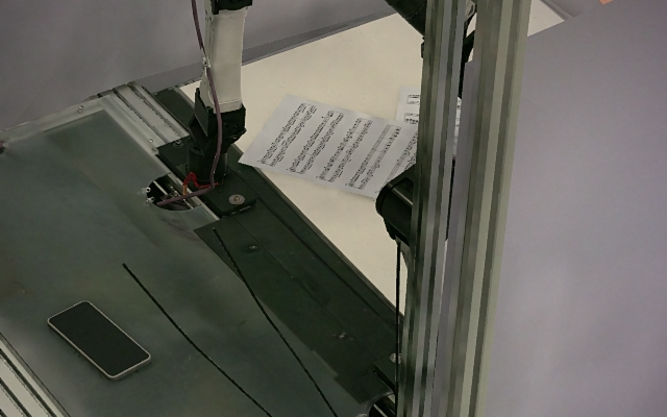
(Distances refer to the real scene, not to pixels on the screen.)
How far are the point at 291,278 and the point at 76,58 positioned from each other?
0.584 m

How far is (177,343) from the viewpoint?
326.1 centimetres

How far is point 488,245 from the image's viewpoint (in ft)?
8.034

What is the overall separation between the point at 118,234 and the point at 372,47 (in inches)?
26.62

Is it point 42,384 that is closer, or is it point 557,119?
point 557,119

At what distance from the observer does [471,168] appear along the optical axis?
2.380 meters

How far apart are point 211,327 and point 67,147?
1.652 ft

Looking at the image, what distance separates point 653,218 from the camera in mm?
2667

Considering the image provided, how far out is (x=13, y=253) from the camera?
11.178ft

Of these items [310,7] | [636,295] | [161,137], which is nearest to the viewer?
[636,295]

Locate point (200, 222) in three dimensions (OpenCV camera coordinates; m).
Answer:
(-0.210, 0.022, 3.485)

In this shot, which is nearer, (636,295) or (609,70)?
(609,70)

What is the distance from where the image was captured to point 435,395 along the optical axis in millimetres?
2597

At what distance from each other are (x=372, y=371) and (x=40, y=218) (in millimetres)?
618

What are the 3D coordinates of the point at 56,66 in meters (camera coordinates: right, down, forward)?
(-0.459, -0.236, 3.653)

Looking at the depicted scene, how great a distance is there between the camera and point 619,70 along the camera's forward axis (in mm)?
2460

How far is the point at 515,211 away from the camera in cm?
248.9
